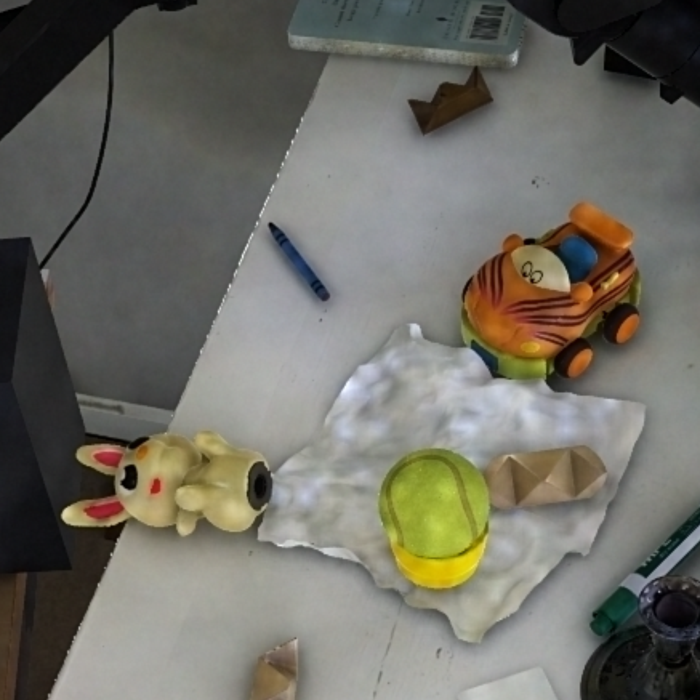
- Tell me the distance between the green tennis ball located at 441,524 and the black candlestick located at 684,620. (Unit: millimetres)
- The estimated distance from the black candlestick located at 684,620 to the green tennis ball located at 441,524 is 140 millimeters.
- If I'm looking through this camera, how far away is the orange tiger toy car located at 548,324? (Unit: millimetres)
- Along the camera's viewing axis, the orange tiger toy car located at 548,324 is 1117 millimeters out.
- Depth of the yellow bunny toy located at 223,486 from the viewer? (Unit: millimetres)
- Measured from the camera, the yellow bunny toy located at 223,486 is 1050 millimeters away.
